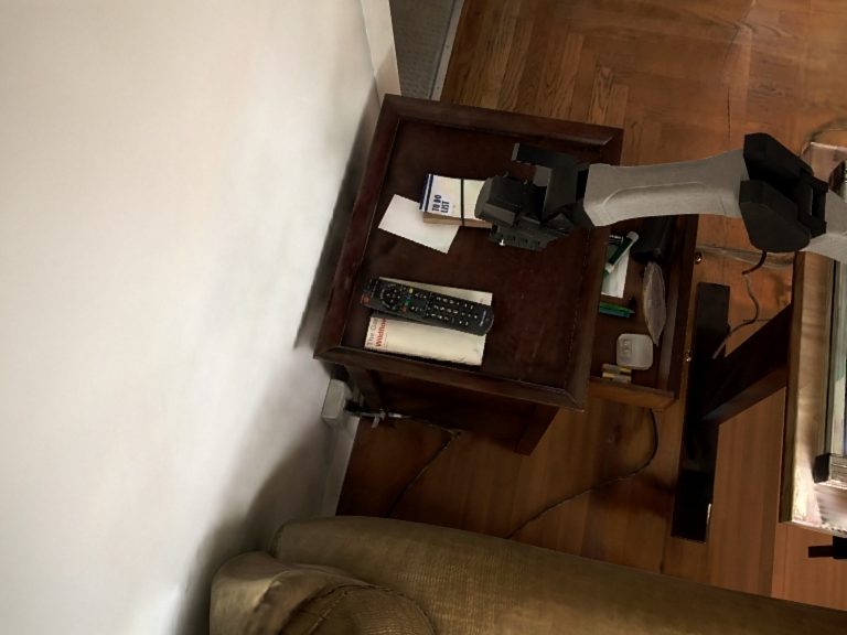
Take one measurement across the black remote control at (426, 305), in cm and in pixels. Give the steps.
Actual size: about 21.1 cm
Edge pixels: (364, 290), (492, 322)
Apparent size = sqrt((492 - 364)^2 + (322 - 290)^2) = 132 px
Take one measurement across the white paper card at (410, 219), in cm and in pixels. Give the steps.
Actual size: about 12.8 cm
Edge pixels: (386, 210), (454, 236)
Apparent size = sqrt((454 - 386)^2 + (236 - 210)^2) = 73 px
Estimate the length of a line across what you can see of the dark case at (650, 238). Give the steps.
Actual size: about 6.2 cm
Edge pixels: (638, 236), (673, 242)
Apparent size = sqrt((673 - 638)^2 + (242 - 236)^2) = 36 px
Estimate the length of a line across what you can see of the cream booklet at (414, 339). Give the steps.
Actual size: about 18.8 cm
Edge pixels: (367, 332), (482, 350)
Apparent size = sqrt((482 - 367)^2 + (350 - 332)^2) = 116 px
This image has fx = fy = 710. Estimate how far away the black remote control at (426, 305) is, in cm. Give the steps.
Depth = focal length * actual size / apparent size = 710 * 21.1 / 132 = 113.5 cm
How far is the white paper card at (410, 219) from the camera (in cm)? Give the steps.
Depth = focal length * actual size / apparent size = 710 * 12.8 / 73 = 124.5 cm
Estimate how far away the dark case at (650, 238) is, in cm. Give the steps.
Depth = focal length * actual size / apparent size = 710 * 6.2 / 36 = 122.3 cm
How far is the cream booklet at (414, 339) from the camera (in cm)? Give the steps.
Depth = focal length * actual size / apparent size = 710 * 18.8 / 116 = 115.1 cm
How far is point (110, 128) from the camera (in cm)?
54.6
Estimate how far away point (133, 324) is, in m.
0.64
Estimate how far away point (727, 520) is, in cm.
165.3
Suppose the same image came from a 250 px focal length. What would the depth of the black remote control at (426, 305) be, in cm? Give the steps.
Depth = focal length * actual size / apparent size = 250 * 21.1 / 132 = 40.0 cm
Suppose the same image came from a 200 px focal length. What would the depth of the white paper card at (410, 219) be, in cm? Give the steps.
Depth = focal length * actual size / apparent size = 200 * 12.8 / 73 = 35.1 cm
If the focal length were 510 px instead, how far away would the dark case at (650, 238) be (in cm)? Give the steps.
Depth = focal length * actual size / apparent size = 510 * 6.2 / 36 = 87.8 cm
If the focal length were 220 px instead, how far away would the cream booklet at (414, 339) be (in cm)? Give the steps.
Depth = focal length * actual size / apparent size = 220 * 18.8 / 116 = 35.7 cm
